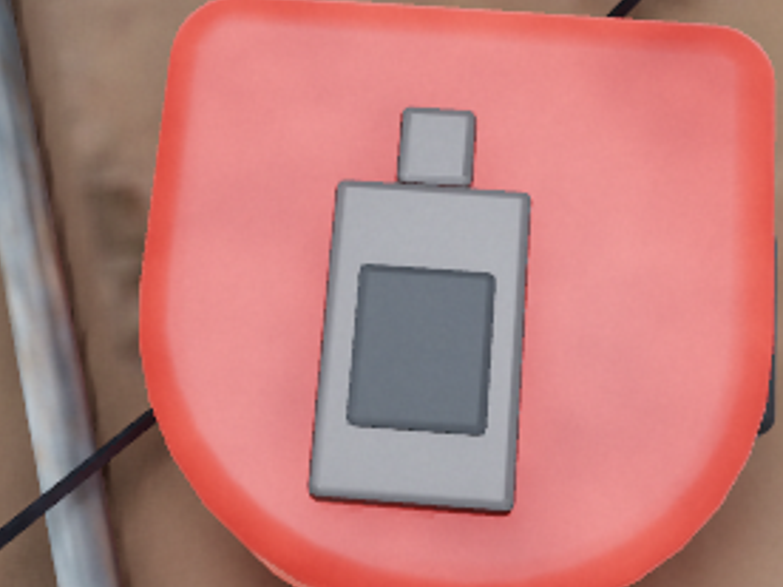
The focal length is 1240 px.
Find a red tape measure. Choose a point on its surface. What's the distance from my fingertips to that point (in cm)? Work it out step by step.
Where the fingertips would meet: at (411, 281), depth ≈ 8.5 cm
Red tape measure: at (458, 347), depth ≈ 12.0 cm
Ahead = object depth - fingertip depth = 12.0 - 8.5 = 3.5 cm
Right of the fingertips ≈ 0.6 cm
Down from the fingertips ≈ 0.3 cm
Total distance = sqrt(ahead^2 + right^2 + down^2) = sqrt(3.5^2 + 0.6^2 + 0.3^2) = 3.6 cm
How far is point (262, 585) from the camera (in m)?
0.156
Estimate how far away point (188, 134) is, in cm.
13.0
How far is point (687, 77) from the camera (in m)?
0.130
